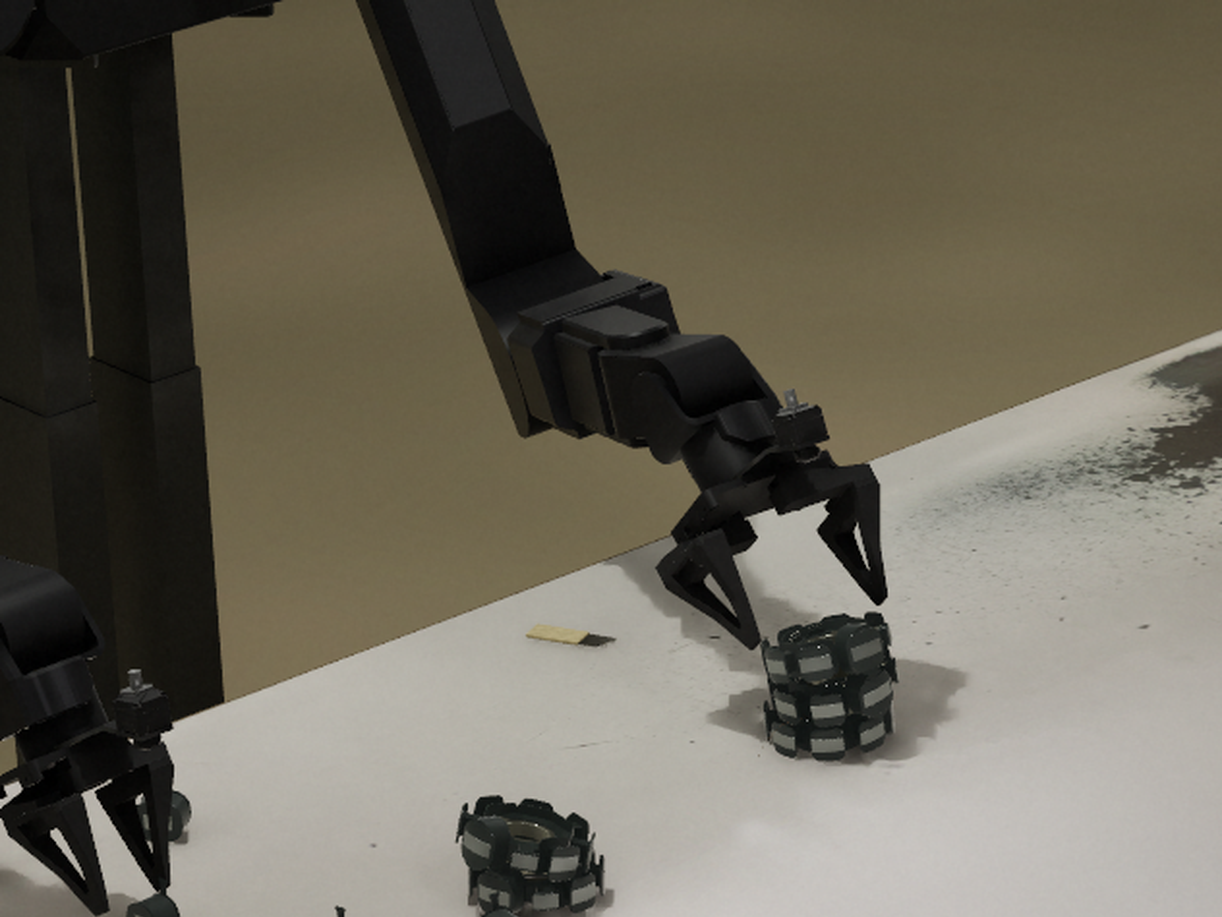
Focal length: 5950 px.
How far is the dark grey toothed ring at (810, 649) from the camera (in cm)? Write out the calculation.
Real size ~ 8.5 cm
Opposite edges: (761, 656), (891, 639)
Size in pixels = sqrt((891 - 761)**2 + (656 - 639)**2) = 131 px
Depth = focal length * real size / size in pixels = 5950 * 8.5 / 131 = 386.1 cm
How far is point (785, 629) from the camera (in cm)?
391.6
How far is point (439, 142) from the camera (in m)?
4.182
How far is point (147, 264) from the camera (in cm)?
428.8
